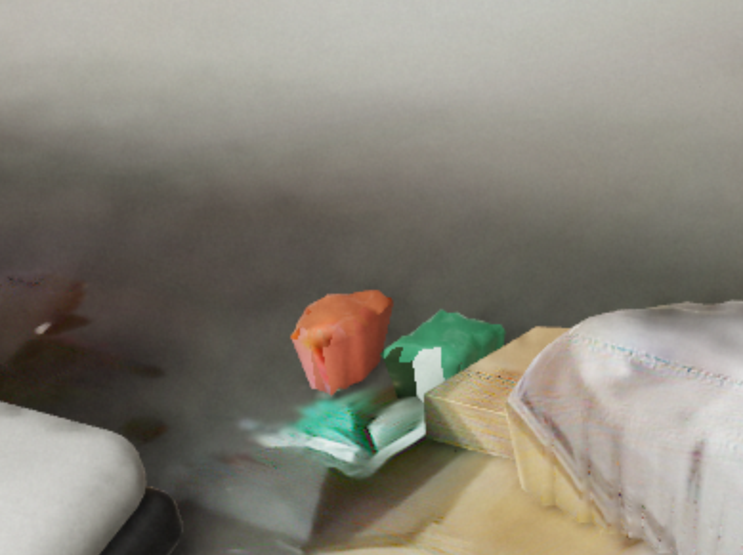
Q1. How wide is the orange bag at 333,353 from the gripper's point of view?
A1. The orange bag at 333,353: about 4.9 inches.

